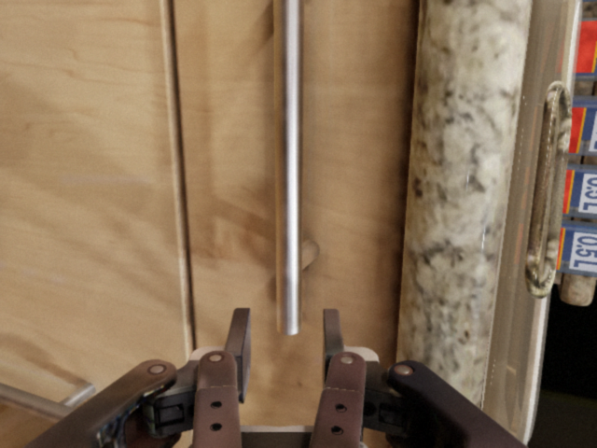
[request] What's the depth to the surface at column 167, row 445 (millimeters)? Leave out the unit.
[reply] 156
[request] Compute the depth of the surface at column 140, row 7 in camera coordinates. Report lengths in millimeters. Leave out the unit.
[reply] 241
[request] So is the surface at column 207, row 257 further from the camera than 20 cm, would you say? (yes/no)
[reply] Yes.
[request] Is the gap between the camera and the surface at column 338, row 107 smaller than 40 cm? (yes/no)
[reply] Yes.
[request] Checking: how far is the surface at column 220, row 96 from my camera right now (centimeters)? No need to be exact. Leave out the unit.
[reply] 24
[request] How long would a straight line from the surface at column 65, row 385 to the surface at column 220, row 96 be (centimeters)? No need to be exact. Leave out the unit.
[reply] 25
